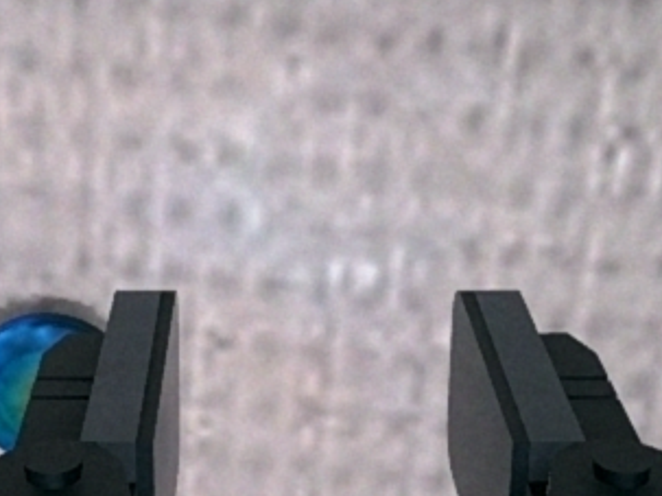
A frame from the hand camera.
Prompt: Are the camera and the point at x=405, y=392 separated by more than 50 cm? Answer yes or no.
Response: no

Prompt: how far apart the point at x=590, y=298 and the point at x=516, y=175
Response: around 2.6 cm

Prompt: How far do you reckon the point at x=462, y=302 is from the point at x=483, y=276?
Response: around 10.0 cm

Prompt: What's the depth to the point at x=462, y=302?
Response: around 17.8 cm

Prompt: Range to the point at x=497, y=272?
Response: around 27.6 cm

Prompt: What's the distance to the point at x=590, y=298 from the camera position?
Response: around 27.9 cm

